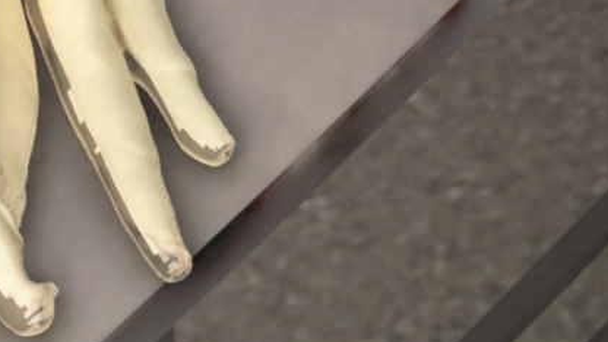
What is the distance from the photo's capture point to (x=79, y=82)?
4.800 ft

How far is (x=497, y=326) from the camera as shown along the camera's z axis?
2195 millimetres

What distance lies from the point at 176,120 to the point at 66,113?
0.058 m

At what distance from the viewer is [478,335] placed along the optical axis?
2.191 metres

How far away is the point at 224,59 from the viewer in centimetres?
149.8

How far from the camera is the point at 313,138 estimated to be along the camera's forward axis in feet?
4.824

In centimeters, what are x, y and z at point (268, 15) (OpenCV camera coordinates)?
(-1.8, -7.9, 151.3)

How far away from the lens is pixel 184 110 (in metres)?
1.463

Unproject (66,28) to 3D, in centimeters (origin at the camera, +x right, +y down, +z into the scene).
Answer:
(-11.8, -7.1, 147.2)

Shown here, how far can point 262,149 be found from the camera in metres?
1.467

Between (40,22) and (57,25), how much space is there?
0.010 meters

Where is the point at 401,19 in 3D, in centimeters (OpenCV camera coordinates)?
(5.0, -7.7, 151.1)

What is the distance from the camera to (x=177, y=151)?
1.467m

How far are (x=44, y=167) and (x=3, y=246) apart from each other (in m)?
0.075

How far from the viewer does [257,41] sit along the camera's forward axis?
150.4 centimetres
